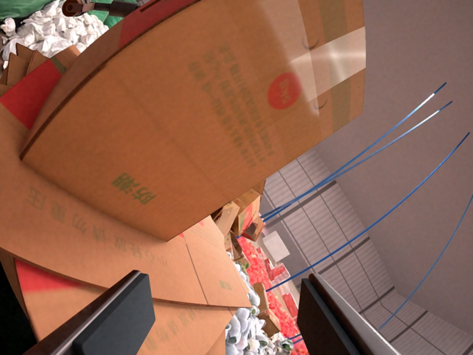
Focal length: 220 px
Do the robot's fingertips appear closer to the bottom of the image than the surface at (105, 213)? yes
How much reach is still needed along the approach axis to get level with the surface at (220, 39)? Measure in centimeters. 5.1 cm
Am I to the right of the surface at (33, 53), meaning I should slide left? yes
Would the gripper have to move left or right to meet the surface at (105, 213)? left
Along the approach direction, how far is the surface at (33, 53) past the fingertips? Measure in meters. 0.091 m
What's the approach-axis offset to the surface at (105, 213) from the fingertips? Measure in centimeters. 10.8 cm
